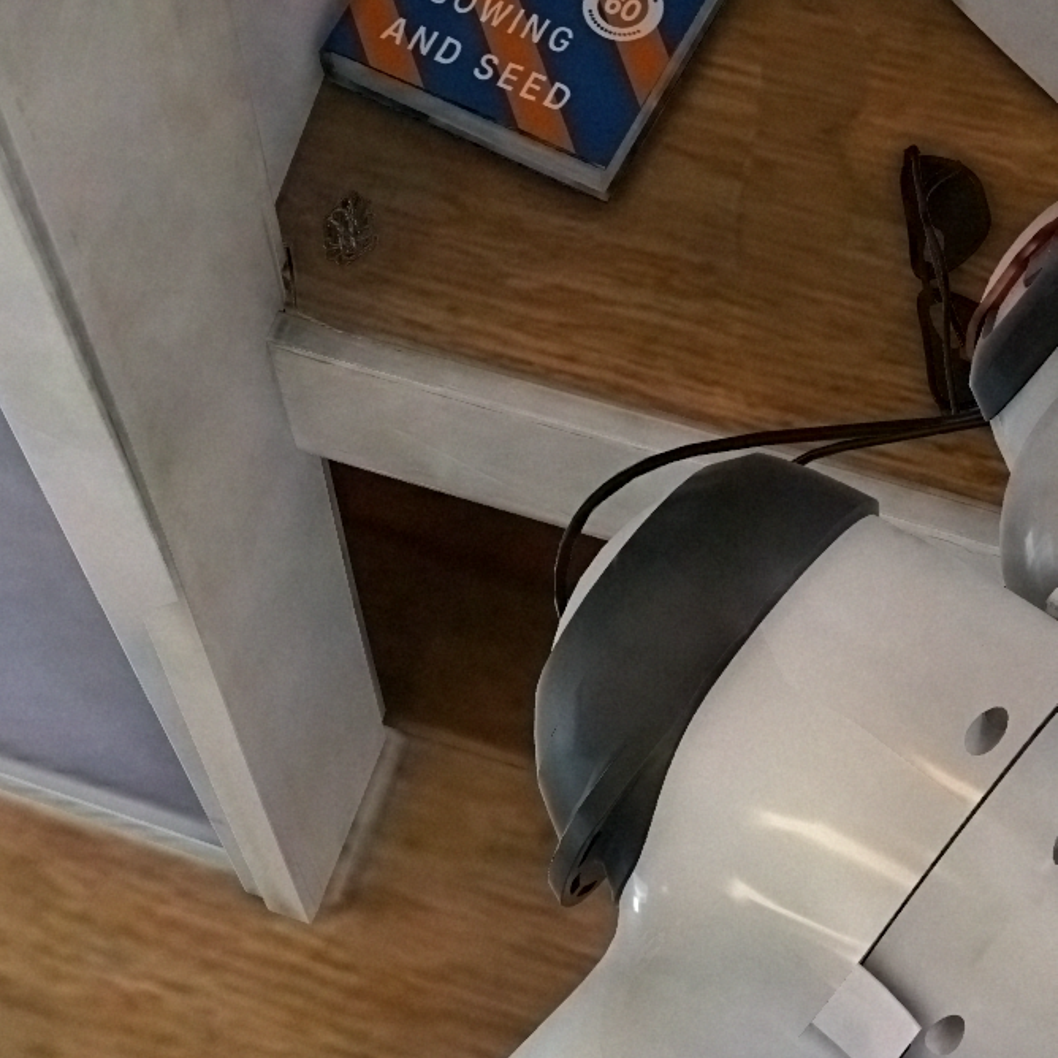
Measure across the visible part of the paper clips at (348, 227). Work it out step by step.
True size: about 3.3 cm
Edge pixels: (343, 196), (354, 261)
Apparent size = sqrt((354 - 343)^2 + (261 - 196)^2) = 66 px
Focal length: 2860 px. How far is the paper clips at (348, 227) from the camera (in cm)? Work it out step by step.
Depth = focal length * true size / apparent size = 2860 * 3.3 / 66 = 143.0 cm
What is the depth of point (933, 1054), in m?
0.641
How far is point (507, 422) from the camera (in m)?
1.374
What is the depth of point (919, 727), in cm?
63.5
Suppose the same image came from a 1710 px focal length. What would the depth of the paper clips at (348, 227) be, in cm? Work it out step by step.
Depth = focal length * true size / apparent size = 1710 * 3.3 / 66 = 85.5 cm
